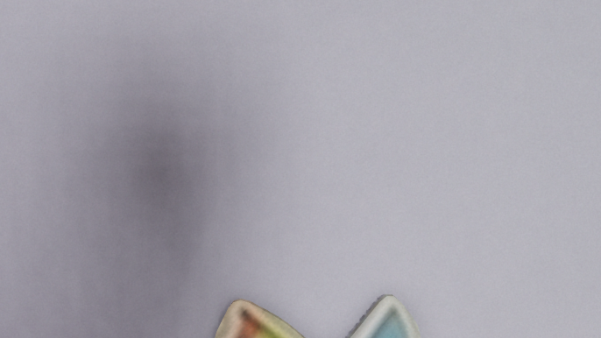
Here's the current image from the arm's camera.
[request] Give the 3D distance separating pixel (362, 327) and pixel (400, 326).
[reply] roughly 1.2 cm
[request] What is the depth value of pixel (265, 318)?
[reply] roughly 18.6 cm
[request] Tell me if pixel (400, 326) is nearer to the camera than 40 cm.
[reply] yes
